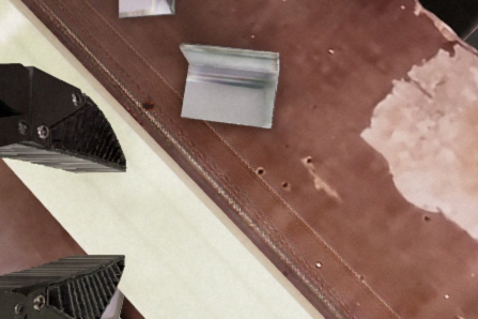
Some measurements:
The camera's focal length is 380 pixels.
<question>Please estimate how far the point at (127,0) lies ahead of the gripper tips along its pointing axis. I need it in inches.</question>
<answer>Approx. 2.2in.</answer>
